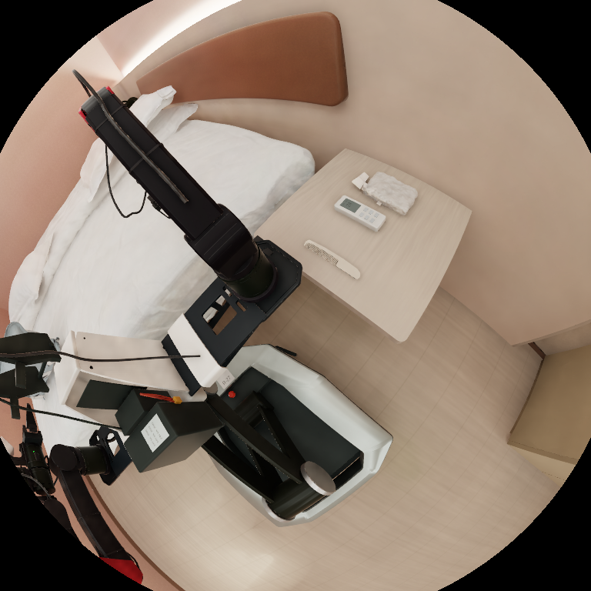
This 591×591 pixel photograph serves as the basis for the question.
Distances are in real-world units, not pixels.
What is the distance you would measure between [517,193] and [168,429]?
2.900 ft

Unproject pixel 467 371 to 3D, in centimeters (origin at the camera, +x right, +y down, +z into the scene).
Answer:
(77.1, 34.0, 76.8)

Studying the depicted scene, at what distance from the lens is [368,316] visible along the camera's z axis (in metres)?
0.469

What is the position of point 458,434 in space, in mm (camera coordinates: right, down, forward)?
(720, 614, 681)

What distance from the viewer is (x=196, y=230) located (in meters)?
0.245

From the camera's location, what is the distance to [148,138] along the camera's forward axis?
0.190 meters

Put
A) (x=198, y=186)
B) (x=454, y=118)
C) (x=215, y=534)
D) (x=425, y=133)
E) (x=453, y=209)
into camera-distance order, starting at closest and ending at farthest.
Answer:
(x=198, y=186) → (x=454, y=118) → (x=425, y=133) → (x=453, y=209) → (x=215, y=534)

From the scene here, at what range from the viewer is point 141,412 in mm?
273

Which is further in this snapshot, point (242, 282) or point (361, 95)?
point (361, 95)

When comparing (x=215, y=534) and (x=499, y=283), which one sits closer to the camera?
(x=499, y=283)

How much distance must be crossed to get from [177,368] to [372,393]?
2.505 feet

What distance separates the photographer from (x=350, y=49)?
30.9cm

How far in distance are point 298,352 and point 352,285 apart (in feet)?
1.793

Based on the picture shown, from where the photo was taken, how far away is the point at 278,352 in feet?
2.347

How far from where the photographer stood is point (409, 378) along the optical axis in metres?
0.826

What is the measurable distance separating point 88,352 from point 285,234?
0.518 m

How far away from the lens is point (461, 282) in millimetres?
776
